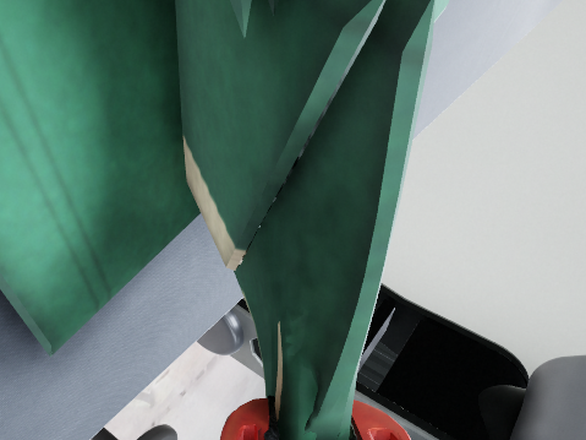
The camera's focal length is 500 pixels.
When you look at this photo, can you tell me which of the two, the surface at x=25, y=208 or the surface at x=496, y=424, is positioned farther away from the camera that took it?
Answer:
surface at x=496, y=424
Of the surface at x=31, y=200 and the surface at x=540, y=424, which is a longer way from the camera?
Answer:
surface at x=540, y=424
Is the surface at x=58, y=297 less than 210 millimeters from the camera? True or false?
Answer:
true
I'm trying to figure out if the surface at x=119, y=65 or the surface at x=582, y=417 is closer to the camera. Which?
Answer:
surface at x=119, y=65
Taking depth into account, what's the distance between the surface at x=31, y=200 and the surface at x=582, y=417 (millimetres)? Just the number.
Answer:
511
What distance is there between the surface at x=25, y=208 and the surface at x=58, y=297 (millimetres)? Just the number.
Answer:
25
